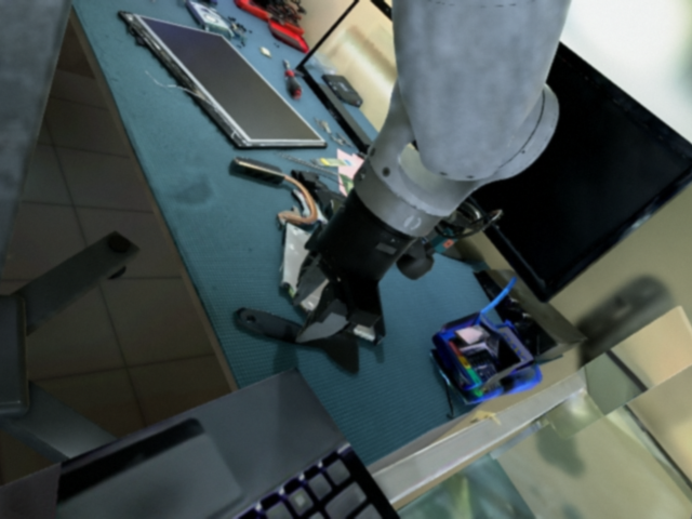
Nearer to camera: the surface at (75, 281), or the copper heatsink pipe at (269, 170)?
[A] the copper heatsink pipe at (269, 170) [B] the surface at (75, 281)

A

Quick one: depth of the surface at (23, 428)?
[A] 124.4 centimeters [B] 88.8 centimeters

B

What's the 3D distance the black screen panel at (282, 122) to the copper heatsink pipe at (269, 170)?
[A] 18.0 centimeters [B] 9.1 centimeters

A

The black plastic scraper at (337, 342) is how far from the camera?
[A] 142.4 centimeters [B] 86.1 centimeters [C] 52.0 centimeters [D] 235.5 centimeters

C

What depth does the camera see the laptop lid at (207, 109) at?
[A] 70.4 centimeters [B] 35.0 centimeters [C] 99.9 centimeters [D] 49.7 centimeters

A

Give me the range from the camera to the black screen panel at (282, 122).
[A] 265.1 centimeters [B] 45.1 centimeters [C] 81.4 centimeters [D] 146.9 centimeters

C

